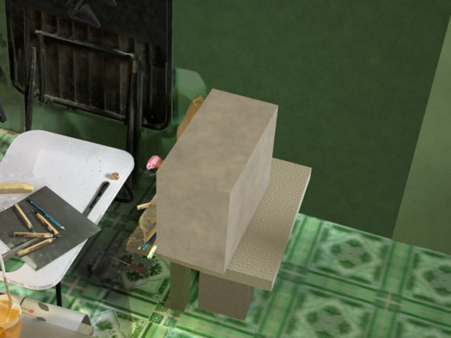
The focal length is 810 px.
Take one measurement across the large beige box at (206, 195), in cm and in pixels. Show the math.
Actual size: about 49.9 cm
Edges: (186, 262), (238, 95)
Size in the image = sqrt((238 - 186)^2 + (262 - 95)^2) = 175 px
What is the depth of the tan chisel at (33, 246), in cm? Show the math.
Actual size: about 12.6 cm
Edges: (17, 254), (58, 236)
Size in the image = sqrt((58 - 17)^2 + (254 - 236)^2) = 45 px
Depth = focal length * actual size / size in the image = 810 * 12.6 / 45 = 226.8 cm
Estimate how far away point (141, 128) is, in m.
2.77
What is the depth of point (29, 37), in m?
2.79
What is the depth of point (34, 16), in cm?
272.7
